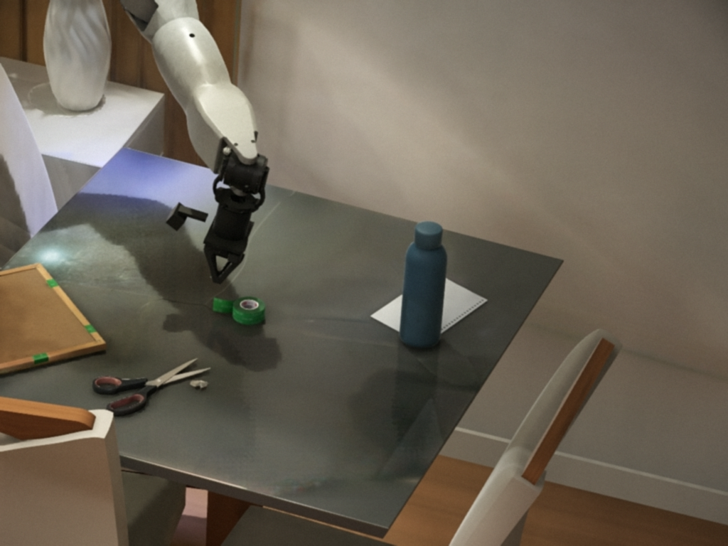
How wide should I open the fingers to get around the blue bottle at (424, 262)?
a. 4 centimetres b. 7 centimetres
b
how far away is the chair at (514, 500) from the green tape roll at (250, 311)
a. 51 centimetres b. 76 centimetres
b
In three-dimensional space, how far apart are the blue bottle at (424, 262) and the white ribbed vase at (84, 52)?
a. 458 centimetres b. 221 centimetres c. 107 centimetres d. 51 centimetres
c
